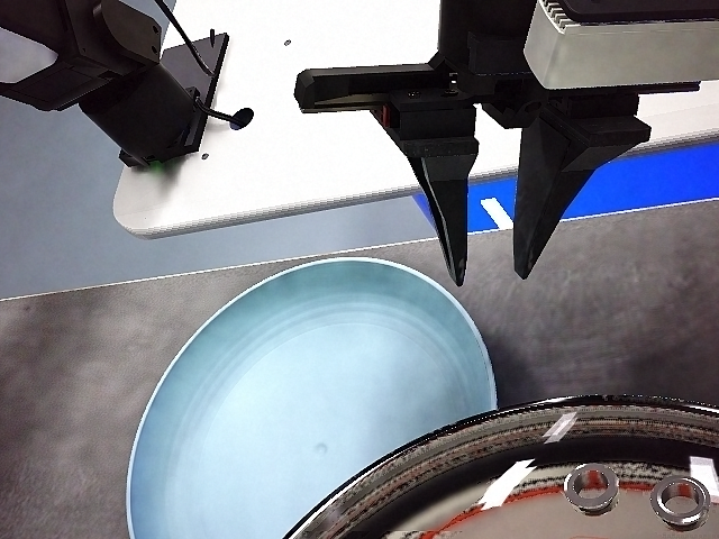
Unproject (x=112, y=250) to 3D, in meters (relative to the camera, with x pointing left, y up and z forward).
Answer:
(0.498, 0.037, 1.837)

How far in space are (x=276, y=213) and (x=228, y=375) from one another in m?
0.119

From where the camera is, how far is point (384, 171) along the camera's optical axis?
541mm

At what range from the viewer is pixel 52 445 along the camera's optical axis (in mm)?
539

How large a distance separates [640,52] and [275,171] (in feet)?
1.115

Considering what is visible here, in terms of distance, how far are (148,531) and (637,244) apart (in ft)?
0.912

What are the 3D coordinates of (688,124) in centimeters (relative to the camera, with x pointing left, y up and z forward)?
(-16.8, 7.4, 46.5)

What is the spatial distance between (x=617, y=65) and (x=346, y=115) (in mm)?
321

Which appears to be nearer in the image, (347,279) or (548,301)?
(548,301)

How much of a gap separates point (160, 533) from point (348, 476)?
0.101m

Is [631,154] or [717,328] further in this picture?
[631,154]

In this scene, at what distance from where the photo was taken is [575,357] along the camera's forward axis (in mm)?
421

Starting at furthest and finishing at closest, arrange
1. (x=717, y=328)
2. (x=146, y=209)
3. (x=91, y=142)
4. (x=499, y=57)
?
(x=91, y=142) > (x=146, y=209) > (x=717, y=328) > (x=499, y=57)

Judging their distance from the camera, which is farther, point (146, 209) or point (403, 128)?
point (146, 209)

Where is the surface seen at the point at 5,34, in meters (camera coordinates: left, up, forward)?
(0.184, 0.122, 0.472)

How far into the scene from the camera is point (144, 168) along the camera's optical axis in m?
0.644

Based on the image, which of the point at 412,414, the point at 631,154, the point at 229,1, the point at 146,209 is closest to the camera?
the point at 412,414

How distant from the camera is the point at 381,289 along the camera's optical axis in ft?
1.564

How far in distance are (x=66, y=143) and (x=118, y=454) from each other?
175.1 centimetres

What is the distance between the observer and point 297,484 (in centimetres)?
44.6

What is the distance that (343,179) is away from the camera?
0.553m

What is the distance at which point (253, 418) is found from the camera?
18.88 inches

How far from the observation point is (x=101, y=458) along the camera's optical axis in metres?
0.517
